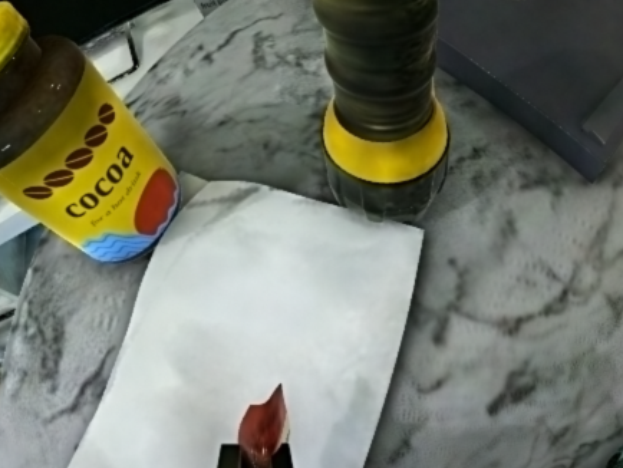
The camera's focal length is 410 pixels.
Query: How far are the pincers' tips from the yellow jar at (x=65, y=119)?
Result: 15.9 cm
